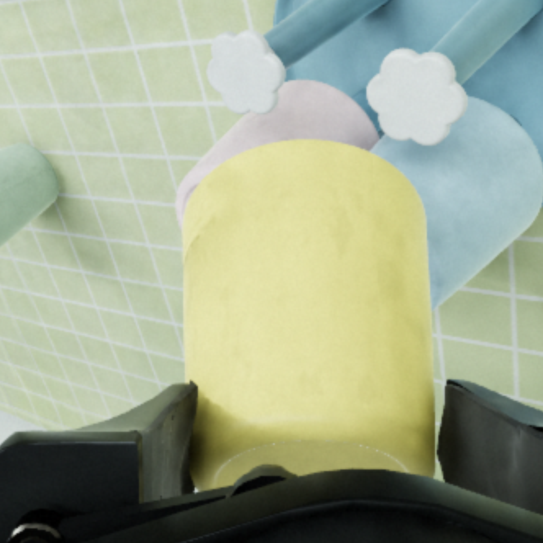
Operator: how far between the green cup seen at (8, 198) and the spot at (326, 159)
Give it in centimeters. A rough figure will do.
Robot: about 40 centimeters
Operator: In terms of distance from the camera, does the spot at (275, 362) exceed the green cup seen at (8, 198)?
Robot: no
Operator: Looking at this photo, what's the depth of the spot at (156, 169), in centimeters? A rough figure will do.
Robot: about 50 centimeters
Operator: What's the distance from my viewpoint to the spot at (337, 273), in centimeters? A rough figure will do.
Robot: about 16 centimeters
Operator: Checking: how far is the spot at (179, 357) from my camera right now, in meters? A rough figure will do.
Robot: about 0.62 meters
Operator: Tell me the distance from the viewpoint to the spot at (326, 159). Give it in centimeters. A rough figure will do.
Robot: about 18 centimeters
